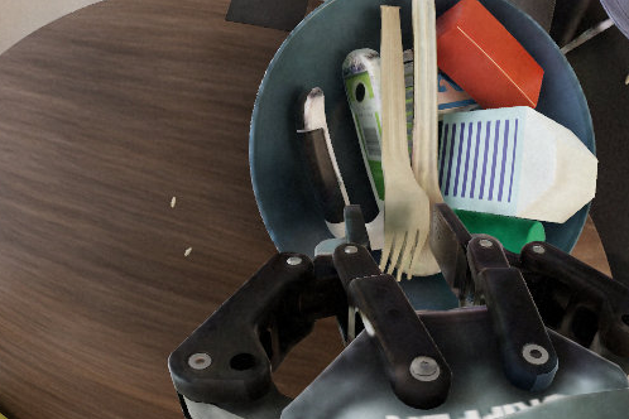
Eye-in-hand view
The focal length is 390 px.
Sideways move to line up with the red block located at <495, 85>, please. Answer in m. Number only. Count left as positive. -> -0.05
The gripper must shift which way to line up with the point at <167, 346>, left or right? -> left
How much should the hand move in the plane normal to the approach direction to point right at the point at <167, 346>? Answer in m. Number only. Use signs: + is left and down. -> (0.14, 0.11)
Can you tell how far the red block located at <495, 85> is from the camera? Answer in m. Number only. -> 0.18
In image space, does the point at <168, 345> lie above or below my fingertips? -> below
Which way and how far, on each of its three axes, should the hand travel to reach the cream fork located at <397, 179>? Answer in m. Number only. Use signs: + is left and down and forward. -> (0.00, -0.01, 0.02)
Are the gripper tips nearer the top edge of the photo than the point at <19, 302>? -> yes
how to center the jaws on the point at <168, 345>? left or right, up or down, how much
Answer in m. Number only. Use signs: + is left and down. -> (0.14, 0.11)
